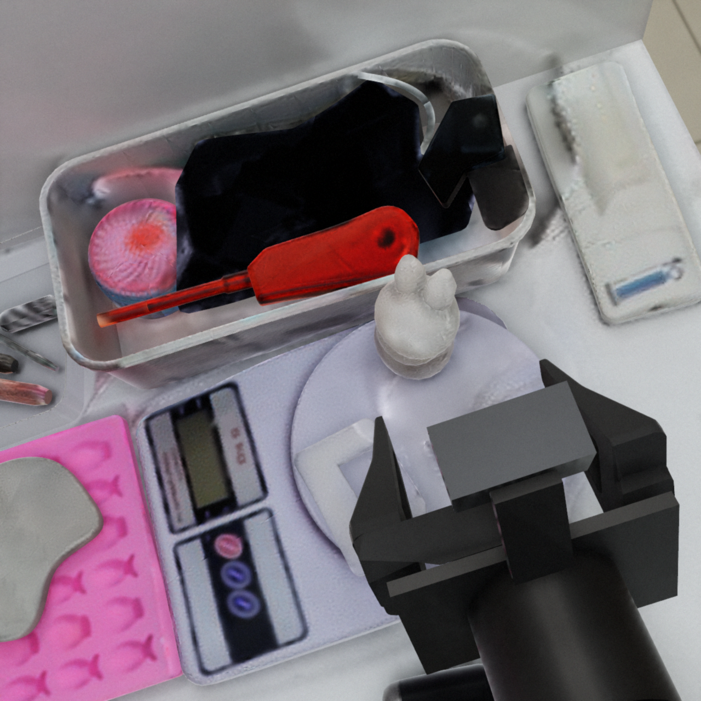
For this image, determine the depth of the short striped cylinder at x=20, y=314.
A) 50 centimeters B) 105 centimeters C) 24 centimeters
A)
Is the white rectangular box at x=653, y=243 at less than 60 centimeters from the camera?
A) Yes B) No
A)
i need the depth for the long thin rod at x=43, y=361
A) 50 centimeters B) 27 centimeters
A)
Camera distance of the red long lighter at x=275, y=268?
A) 10 centimeters B) 44 centimeters C) 21 centimeters
B)
Could you work out the distance between the long thin rod at x=43, y=361 and the short striped cylinder at x=20, y=314?
A) 1 centimeter B) 2 centimeters C) 3 centimeters D) 5 centimeters
C)
